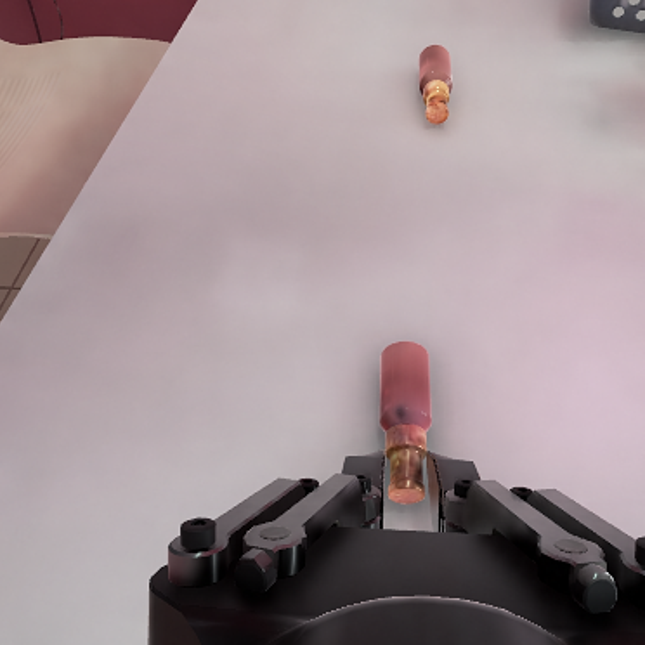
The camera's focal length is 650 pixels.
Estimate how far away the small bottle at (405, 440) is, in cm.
23.3
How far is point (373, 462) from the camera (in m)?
0.18
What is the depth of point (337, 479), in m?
0.14
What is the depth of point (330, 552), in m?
0.12
